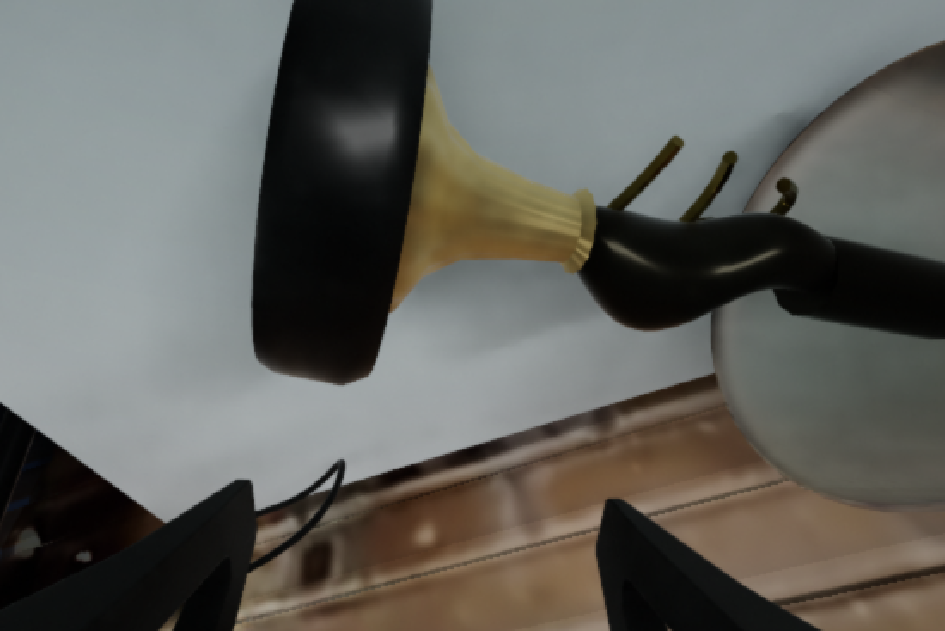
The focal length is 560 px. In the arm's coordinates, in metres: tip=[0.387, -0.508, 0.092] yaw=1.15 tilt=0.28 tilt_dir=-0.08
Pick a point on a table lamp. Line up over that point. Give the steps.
Table lamp: at (932, 196)
Where the gripper would land: (407, 286)
Offset right in the picture ≈ 0.244 m
Offset up in the picture ≈ -0.016 m (as if seen from straight overhead; perspective puts the point's pixel above the landing spot)
Picture right, in the arm's axes = (cos(yaw), sin(yaw)) = (cos(1.15), sin(1.15)) = (0.408, 0.913)
Picture up, in the arm's axes = (-sin(yaw), cos(yaw)) = (-0.913, 0.408)
Move = offset right · picture right + offset up · picture up = 0.244 · (0.408, 0.913) + (-0.016) · (-0.913, 0.408) = (0.114, 0.216) m
Target = tip + move = (0.387, -0.508) + (0.114, 0.216) = (0.501, -0.292) m
Distance to move = √(0.114² + 0.216²) = 0.244 m
Lined up to begin with (within 0.02 m)? 0.244 ≥ 0.02, so no
